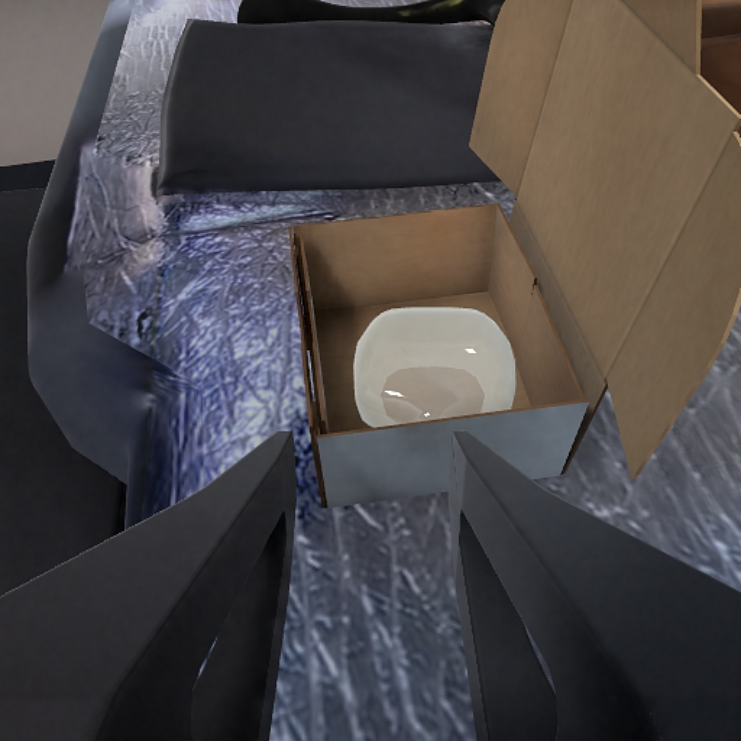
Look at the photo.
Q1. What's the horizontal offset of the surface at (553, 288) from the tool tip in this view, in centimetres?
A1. right: 4.2 cm

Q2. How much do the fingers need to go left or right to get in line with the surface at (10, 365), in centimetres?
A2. left: 20.1 cm

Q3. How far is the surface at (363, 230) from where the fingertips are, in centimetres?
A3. 8.1 cm

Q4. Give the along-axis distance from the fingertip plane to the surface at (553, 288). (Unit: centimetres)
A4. 5.1 cm

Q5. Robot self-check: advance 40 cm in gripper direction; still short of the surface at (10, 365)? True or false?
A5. false

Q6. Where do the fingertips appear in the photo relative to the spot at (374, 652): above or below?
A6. above

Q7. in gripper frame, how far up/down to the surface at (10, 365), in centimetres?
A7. down: 11.1 cm

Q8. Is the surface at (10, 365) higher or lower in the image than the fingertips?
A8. higher

